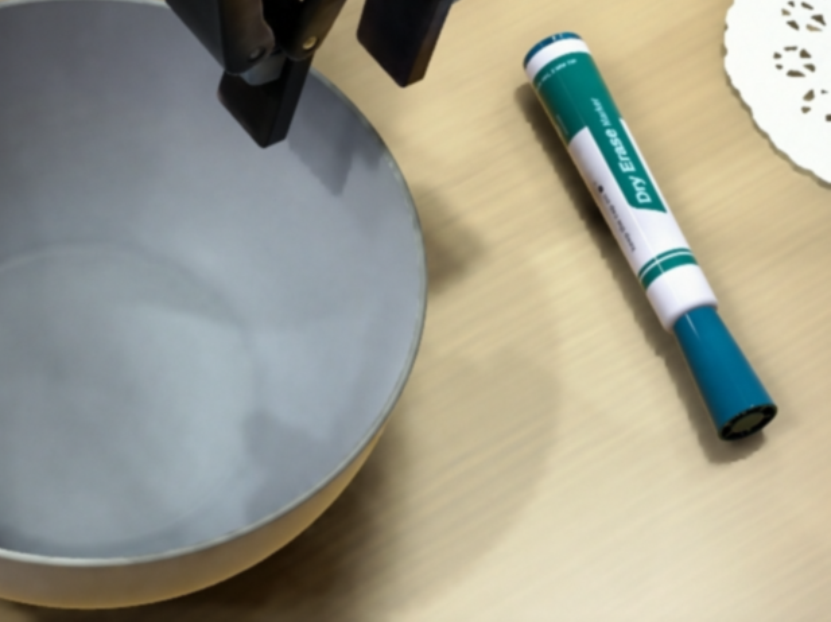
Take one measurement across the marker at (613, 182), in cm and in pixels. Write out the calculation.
True size ~ 1.8 cm
Edges: (591, 195), (647, 165)
Apparent size = sqrt((647 - 591)**2 + (195 - 165)**2) = 64 px
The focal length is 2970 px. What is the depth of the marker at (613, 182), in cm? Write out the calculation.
Distance = focal length * true size / apparent size = 2970 * 1.8 / 64 = 83.5 cm
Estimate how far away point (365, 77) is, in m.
0.861
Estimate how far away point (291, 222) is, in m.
0.807
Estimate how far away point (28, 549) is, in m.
0.767
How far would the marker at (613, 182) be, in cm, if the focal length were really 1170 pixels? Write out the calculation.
Distance = focal length * true size / apparent size = 1170 * 1.8 / 64 = 32.9 cm
